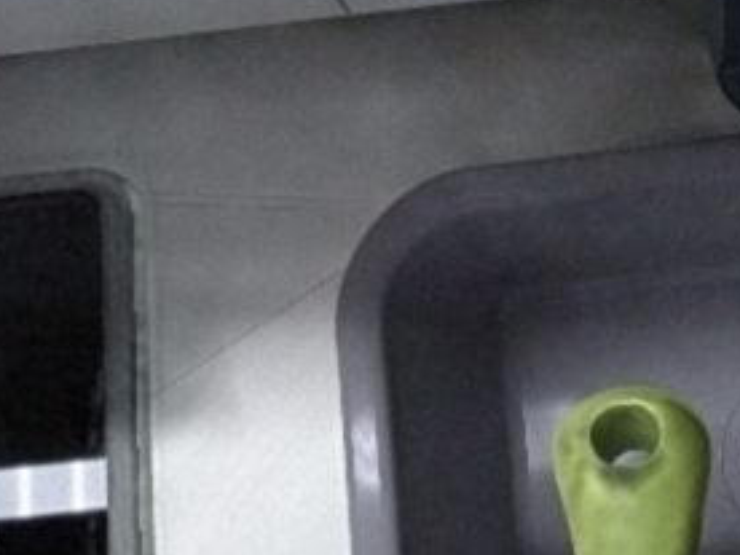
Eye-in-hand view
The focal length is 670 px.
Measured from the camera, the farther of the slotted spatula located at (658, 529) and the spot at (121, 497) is the spot at (121, 497).
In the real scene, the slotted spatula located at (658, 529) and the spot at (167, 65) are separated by 18.5 centimeters, point to point.
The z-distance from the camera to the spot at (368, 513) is 16.4 centimeters.
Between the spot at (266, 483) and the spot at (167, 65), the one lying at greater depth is the spot at (167, 65).
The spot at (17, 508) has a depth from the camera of 19.8 centimeters.
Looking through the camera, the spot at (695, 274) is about 20.7 centimeters away.
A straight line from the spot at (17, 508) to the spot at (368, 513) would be 8.5 centimeters long.
